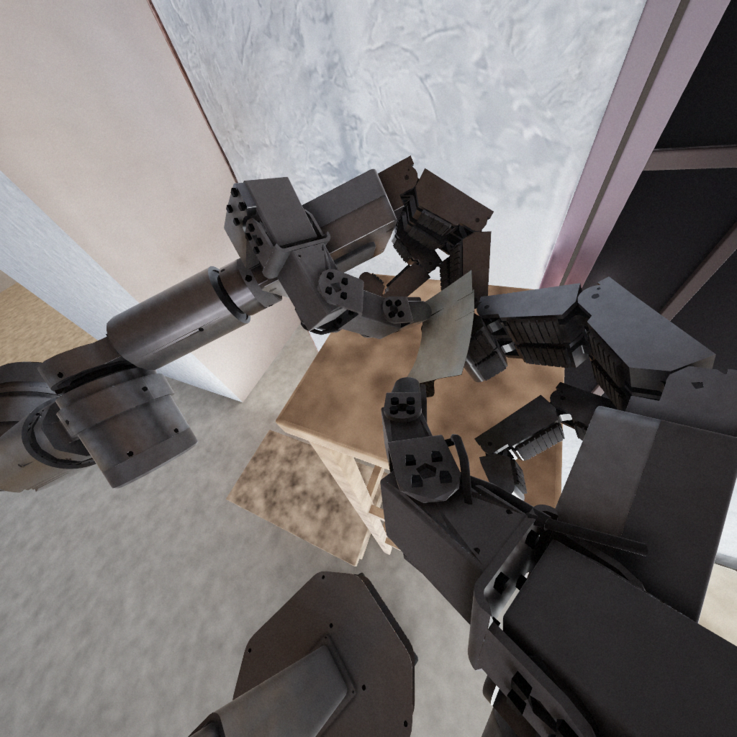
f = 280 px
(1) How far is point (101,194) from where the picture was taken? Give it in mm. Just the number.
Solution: 1196
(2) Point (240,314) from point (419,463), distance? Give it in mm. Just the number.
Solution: 203
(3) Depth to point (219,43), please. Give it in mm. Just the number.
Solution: 439
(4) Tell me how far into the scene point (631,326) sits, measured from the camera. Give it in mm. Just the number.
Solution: 115
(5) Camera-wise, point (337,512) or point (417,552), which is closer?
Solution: point (417,552)
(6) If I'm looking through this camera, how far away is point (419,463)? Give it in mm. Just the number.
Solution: 90
